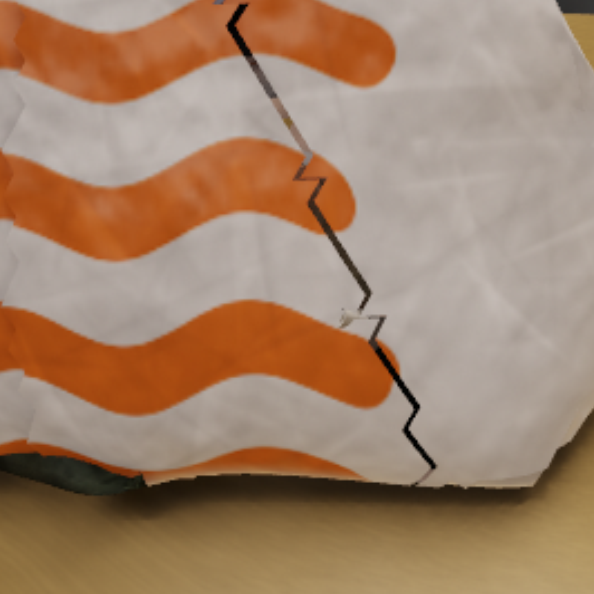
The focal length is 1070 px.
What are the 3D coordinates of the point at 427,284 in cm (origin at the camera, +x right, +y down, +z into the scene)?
(3.6, -0.3, 29.6)

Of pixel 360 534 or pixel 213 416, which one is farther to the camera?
pixel 360 534

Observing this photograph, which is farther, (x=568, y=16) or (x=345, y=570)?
(x=568, y=16)

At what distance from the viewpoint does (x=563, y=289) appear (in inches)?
11.92

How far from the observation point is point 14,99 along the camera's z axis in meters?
0.316

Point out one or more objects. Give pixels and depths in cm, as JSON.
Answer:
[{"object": "white plastic bag", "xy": [454, 121], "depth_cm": 29.3}]

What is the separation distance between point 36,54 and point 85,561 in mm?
155

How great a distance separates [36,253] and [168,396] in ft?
0.181

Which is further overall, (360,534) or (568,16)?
(568,16)

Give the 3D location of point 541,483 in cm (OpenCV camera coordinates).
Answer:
(7.6, 5.8, 33.1)

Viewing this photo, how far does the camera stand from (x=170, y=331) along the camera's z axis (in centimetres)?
30.2

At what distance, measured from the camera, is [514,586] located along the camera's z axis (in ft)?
0.993

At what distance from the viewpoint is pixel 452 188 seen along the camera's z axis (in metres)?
0.296

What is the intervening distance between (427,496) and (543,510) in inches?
1.44

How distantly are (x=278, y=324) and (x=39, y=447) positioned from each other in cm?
8.8

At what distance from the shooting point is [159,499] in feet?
1.189

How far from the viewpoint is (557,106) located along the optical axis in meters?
0.294

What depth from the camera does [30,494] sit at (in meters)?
0.378
